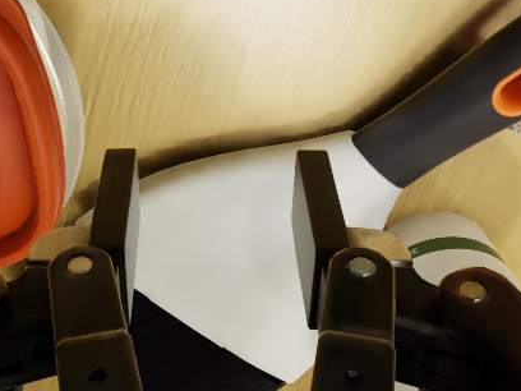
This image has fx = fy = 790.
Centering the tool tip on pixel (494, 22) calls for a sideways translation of 11.8 centimetres right.
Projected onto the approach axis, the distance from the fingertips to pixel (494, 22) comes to 14.9 centimetres.
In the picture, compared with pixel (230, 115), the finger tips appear lower.
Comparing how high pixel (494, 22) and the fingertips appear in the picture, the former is higher.
